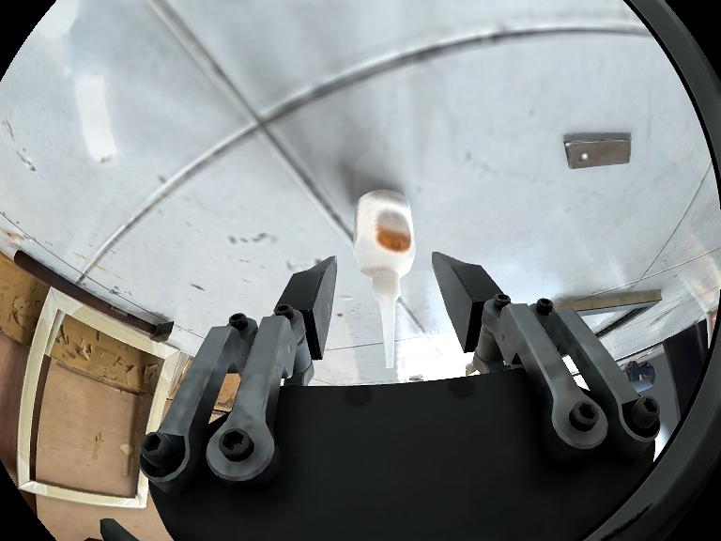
Question: Which is farther away in this picture, the brown panel at 93,407 or the dark brown rod at 69,287?
Answer: The brown panel.

Question: Tell me which of the point at 448,537 and the point at 404,271 sits nearer to the lens.
Answer: The point at 448,537.

Question: Check which of the point at 144,464 and the white glue bottle at 391,231 is farther from the camera.
Answer: The white glue bottle at 391,231.

Question: the depth at the point at 529,325? Measure in centimeters. Round it. Write numbers in words.
Answer: Five centimetres.

Question: Along the viewing direction, how far away is the point at 514,425? Measure in centimeters. Round it. Write numbers in words.
Answer: Four centimetres.

